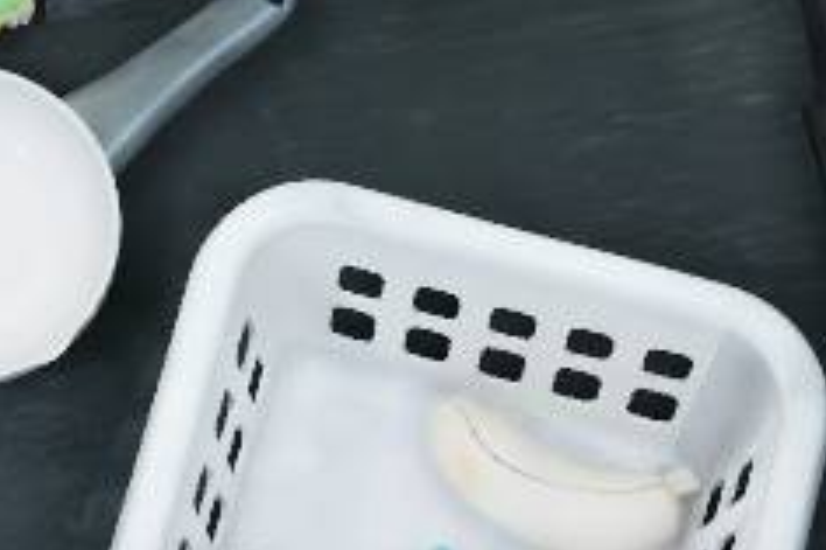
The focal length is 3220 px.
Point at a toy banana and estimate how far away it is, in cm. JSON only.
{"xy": [617, 527], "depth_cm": 105.1}
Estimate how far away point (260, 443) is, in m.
1.100
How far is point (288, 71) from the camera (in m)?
1.158
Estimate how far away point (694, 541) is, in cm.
105.8
